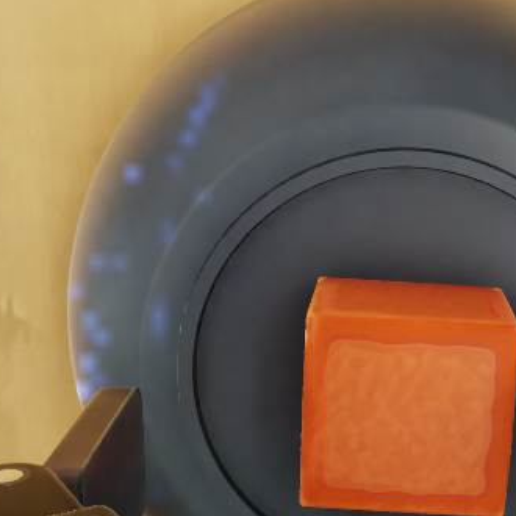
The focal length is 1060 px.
What depth would a depth sensor at the camera report for the red cube block? Measure in m. Format: JSON -> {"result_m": 0.187}
gripper aperture needed for the red cube block? Measure in m. Format: JSON -> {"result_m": 0.037}
